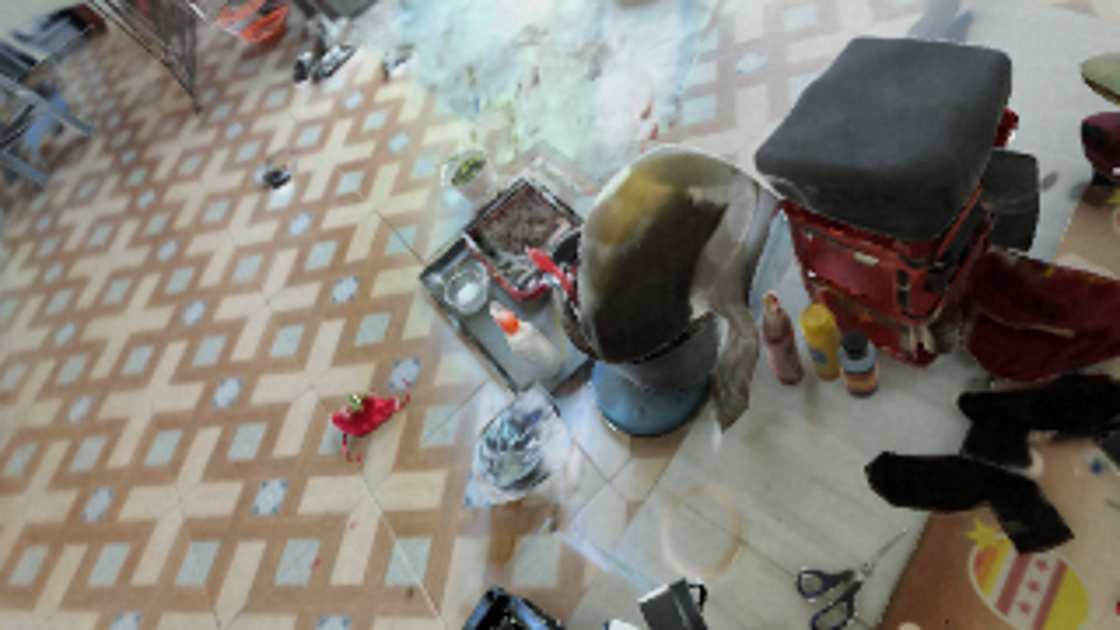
I'd like to know the width of the crumpled plastic bag at (519, 456). Give it in centimetres. Tell me briefly.
Somewhere near 21.9 centimeters.
Please report the distance between the lens and the maroon bag at (1034, 341). Give it in centimetres. Tell me briefly.
111.2 centimeters.
Do you think the black laundry at (1114, 407) or the crumpled plastic bag at (519, 456) is closer to the camera? Tell me briefly.
The black laundry is closer to the camera.
dist the maroon bag at (1034, 341) to the crumpled plastic bag at (519, 456) in centimetres? Tell me briefly.
It's about 92.2 centimeters.
